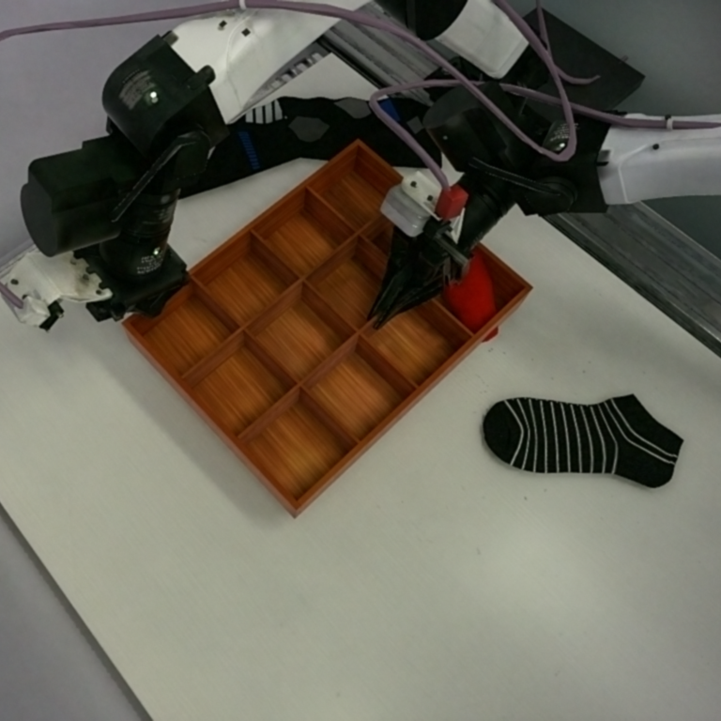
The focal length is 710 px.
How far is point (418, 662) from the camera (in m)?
0.677
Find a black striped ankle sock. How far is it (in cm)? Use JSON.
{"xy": [596, 443], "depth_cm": 75.2}
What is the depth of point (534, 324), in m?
0.818
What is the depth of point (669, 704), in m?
0.654
